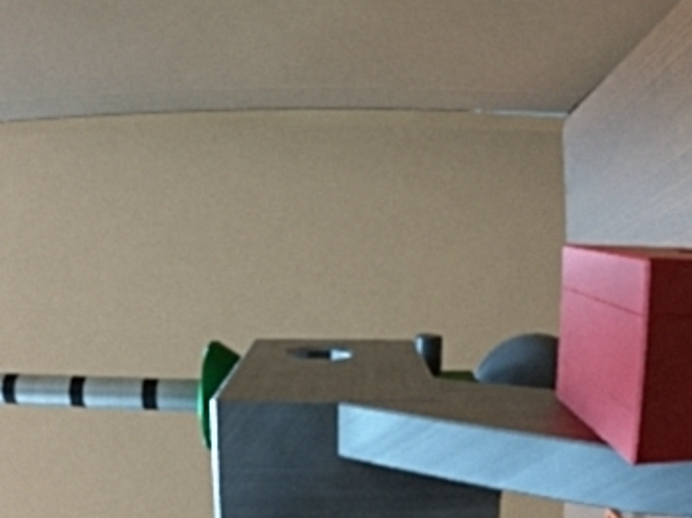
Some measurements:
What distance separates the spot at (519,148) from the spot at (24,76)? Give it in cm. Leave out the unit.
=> 60.2
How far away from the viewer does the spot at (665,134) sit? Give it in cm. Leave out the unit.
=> 60.2
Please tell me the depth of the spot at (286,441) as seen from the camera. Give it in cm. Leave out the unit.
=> 8.1
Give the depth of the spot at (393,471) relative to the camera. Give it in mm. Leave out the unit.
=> 81
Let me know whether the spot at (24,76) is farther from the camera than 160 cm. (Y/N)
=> N.
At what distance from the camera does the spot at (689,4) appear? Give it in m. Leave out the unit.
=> 0.540
